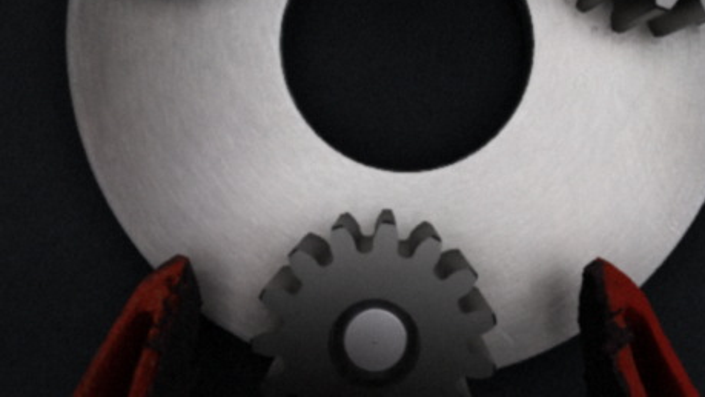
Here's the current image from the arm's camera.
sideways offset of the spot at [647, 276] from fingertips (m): right 0.05
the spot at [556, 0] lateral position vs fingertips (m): right 0.03
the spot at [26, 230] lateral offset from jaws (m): left 0.08
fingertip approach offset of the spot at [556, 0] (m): 0.06
